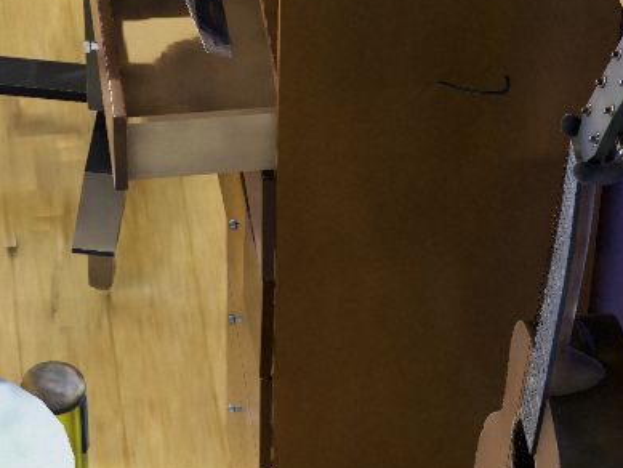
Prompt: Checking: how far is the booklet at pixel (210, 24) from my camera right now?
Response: About 4.05 meters.

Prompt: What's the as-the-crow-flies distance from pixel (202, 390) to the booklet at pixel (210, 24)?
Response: About 1.17 meters.

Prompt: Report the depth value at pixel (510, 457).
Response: About 4.00 meters.

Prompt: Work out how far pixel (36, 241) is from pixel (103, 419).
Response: About 0.36 meters.

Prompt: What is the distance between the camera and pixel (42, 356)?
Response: About 5.17 meters.

